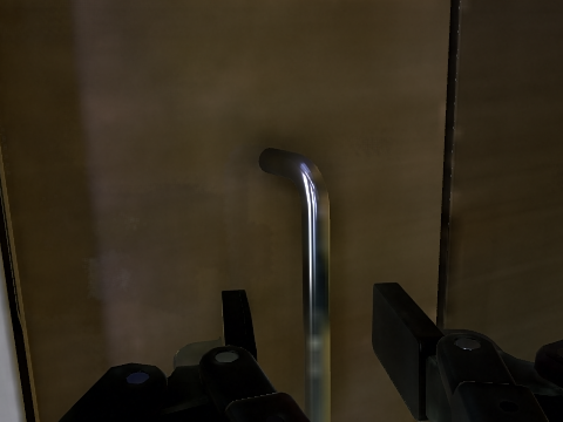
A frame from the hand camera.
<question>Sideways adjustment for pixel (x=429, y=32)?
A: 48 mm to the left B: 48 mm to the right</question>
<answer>B</answer>
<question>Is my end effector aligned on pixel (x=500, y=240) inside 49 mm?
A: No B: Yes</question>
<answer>A</answer>
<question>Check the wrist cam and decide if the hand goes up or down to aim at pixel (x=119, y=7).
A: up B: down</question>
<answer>A</answer>
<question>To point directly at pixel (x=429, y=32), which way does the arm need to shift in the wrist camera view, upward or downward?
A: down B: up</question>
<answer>B</answer>
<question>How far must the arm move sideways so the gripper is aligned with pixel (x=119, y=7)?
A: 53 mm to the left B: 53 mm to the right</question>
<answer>A</answer>
